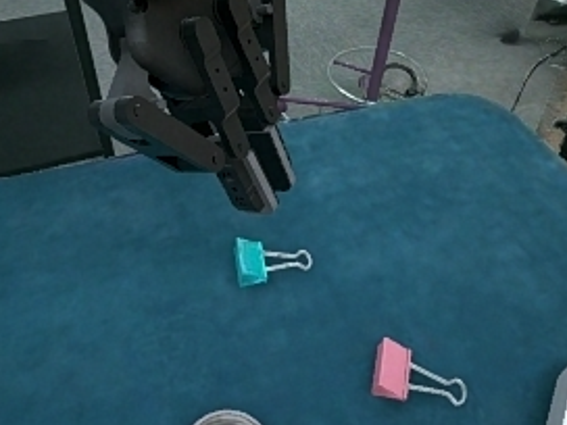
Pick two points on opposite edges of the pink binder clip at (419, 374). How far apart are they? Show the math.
Physical span ≈ 5.8 cm
Edges: (375, 365), (464, 384)
Span in the image = √((464 − 375)² + (384 − 365)²) = 91 px
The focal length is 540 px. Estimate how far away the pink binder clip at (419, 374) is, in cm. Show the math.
Distance from the camera = focal length × physical span ÷ span in the image = 540 × 5.8 ÷ 91 = 34.4 cm
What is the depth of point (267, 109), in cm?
27.2
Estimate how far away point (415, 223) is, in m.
0.426
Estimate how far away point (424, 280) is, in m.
0.389
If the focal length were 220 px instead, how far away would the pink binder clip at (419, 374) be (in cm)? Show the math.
Distance from the camera = focal length × physical span ÷ span in the image = 220 × 5.8 ÷ 91 = 14.0 cm
